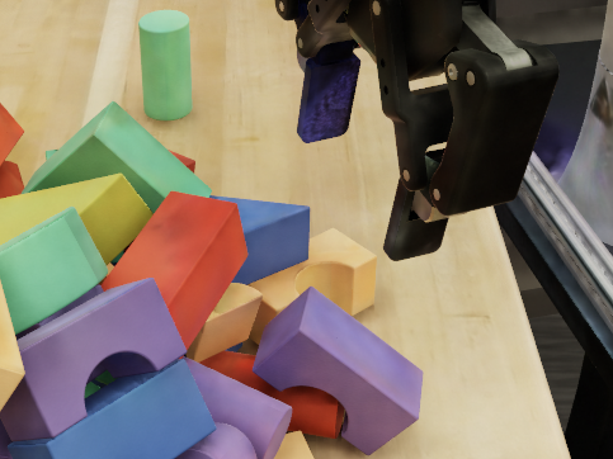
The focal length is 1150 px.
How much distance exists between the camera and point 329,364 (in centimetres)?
55.3

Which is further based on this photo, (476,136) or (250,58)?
(250,58)

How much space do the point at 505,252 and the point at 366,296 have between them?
4.56 inches

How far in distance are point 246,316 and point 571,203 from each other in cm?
46.6

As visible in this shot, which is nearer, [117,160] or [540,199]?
[117,160]

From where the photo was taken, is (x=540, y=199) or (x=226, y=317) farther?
(x=540, y=199)

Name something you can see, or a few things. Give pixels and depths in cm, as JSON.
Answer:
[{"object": "purple block", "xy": [123, 331], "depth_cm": 48.3}]

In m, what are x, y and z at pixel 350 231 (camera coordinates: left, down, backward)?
(-0.028, 0.001, -0.744)

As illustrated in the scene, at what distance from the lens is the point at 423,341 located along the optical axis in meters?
0.659

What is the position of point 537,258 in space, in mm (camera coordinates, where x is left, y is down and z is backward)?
(-189, 23, -958)

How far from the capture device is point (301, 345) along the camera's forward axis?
1.801 feet

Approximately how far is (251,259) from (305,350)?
0.093 meters

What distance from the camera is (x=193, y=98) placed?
88.3cm

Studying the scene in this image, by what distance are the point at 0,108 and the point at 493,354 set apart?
1.017 feet

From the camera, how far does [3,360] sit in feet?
1.418

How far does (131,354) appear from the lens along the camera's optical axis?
1.603 ft

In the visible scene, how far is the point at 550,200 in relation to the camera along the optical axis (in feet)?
3.201

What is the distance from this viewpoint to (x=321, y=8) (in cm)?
41.8
